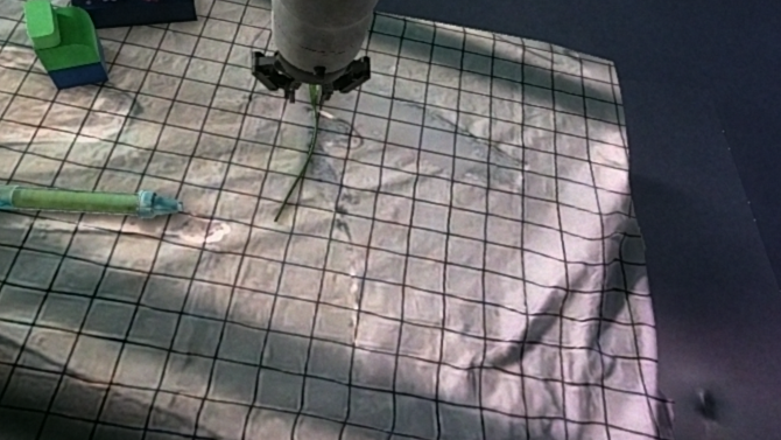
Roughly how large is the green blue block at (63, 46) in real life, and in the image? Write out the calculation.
Real size ≈ 7.3 cm
Opposite edges: (56, 8), (67, 67)
Size in pixels = sqrt((67 - 56)^2 + (67 - 8)^2) = 60 px
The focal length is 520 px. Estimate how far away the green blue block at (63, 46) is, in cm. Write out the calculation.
Distance = focal length * real size / size in pixels = 520 * 7.3 / 60 = 63.3 cm
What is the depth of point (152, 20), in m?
0.73
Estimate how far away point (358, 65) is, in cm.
57.9
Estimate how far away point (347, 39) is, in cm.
44.1
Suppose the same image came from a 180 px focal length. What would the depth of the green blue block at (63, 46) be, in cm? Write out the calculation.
Distance = focal length * real size / size in pixels = 180 * 7.3 / 60 = 21.9 cm
